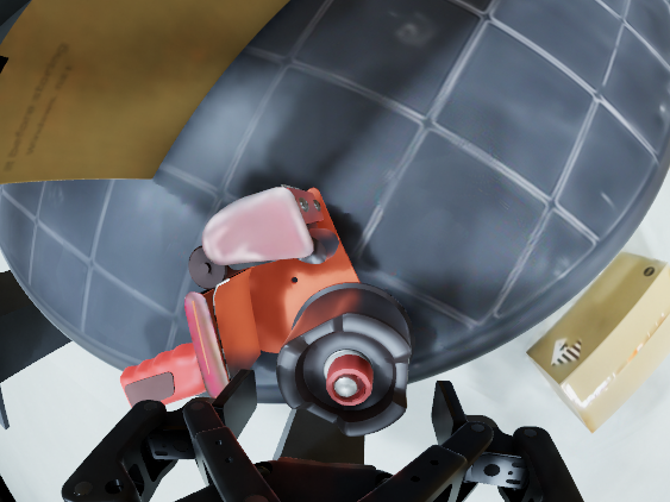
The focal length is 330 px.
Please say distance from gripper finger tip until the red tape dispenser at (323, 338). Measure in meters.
0.026m
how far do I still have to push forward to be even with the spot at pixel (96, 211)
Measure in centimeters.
5.5cm
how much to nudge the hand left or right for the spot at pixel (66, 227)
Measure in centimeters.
26.2cm left
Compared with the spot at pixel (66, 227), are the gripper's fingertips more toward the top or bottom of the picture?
Bottom
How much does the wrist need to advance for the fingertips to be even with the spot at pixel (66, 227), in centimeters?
5.6cm
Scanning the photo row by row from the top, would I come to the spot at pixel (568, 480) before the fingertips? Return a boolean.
False
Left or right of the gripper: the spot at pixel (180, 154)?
Left
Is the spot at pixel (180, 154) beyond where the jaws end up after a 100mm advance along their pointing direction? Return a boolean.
False
